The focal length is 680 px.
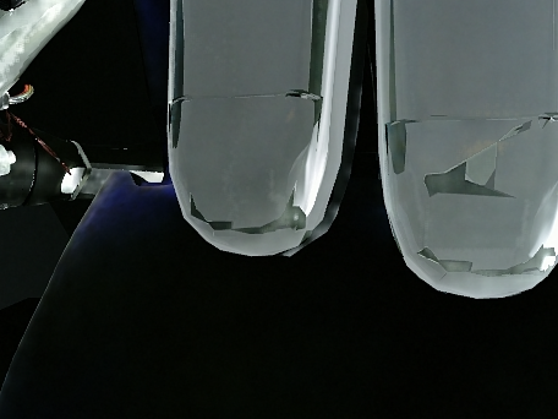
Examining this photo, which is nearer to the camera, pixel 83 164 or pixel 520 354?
pixel 520 354

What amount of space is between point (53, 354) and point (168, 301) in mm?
15

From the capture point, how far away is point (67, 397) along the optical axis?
78 millimetres

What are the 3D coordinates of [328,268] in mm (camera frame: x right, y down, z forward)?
(6, 7, 84)

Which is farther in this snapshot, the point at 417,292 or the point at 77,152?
the point at 77,152

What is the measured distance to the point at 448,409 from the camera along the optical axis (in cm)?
6.8

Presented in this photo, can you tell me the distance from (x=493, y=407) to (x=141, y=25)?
0.07 m

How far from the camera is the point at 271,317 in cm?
8.0

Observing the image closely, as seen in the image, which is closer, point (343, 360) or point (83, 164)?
point (343, 360)

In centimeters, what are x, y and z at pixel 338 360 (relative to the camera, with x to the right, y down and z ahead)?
(0.7, 1.7, 7.5)

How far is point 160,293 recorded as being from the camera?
0.08m

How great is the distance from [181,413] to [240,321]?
0.01 metres

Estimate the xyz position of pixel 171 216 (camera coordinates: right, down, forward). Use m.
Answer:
(-0.015, 0.001, 0.094)

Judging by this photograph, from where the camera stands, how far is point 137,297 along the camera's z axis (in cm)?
8.5

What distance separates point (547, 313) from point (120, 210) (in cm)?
5.9

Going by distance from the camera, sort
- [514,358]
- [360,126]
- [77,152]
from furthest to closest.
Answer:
[77,152], [360,126], [514,358]

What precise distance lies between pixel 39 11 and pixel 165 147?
0.19 meters

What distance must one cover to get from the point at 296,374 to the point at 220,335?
0.01m

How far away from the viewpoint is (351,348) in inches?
2.98

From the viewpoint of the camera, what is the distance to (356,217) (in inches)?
3.49

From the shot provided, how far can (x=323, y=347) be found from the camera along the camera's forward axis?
0.08 m

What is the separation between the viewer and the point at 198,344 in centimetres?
7.8

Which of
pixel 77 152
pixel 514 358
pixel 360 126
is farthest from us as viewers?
pixel 77 152
